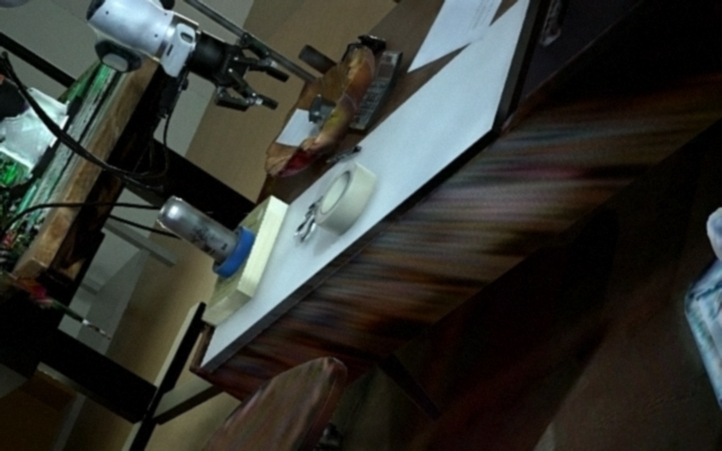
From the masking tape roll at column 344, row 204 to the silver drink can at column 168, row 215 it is 1.4 feet.
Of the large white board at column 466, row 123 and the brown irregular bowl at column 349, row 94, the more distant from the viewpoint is the brown irregular bowl.
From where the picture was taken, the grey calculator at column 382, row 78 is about 10.3 feet away.
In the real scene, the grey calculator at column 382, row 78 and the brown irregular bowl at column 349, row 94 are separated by 0.2 feet, point to point.
